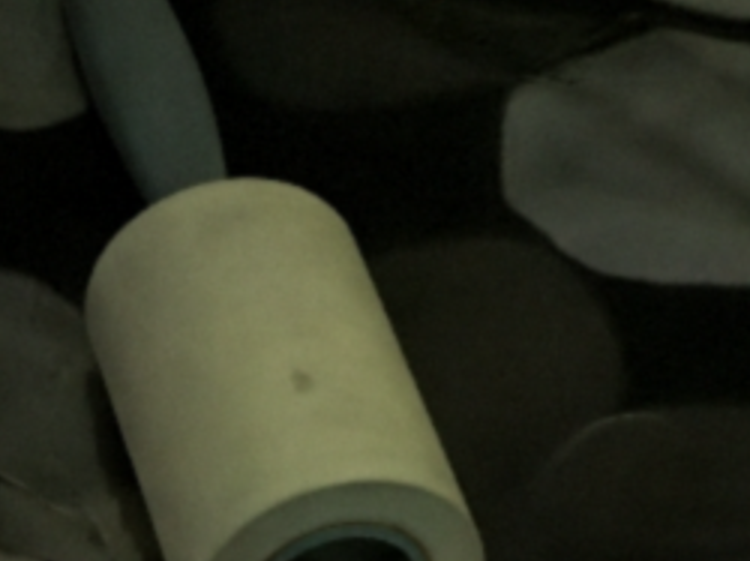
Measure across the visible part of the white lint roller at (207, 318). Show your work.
Real size ≈ 6.0 cm
Opposite edges: (96, 355), (365, 266)
Size in the image = sqrt((365 - 96)^2 + (355 - 266)^2) = 283 px
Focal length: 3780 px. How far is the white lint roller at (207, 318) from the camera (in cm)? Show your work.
Distance from the camera = focal length * real size / size in the image = 3780 * 6.0 / 283 = 80.1 cm
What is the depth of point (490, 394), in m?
0.839
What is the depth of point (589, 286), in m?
0.849
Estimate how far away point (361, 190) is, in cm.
87.1
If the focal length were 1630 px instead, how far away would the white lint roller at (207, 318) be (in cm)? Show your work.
Distance from the camera = focal length * real size / size in the image = 1630 * 6.0 / 283 = 34.6 cm
